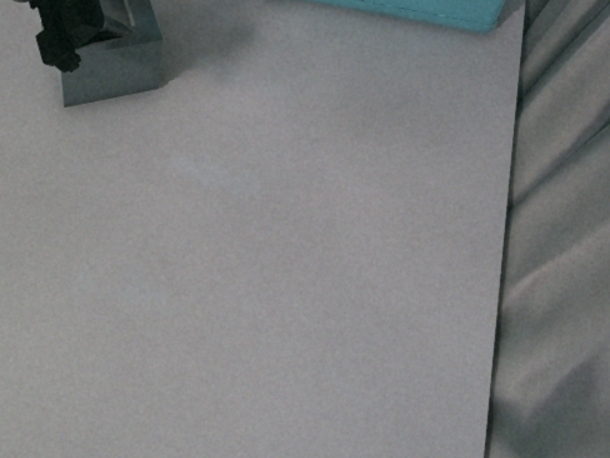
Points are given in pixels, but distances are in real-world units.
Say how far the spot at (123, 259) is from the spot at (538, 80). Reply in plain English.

About 448 millimeters.

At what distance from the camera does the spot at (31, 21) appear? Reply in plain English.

That's 834 millimeters.

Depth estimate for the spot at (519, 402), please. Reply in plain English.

That's 731 millimeters.

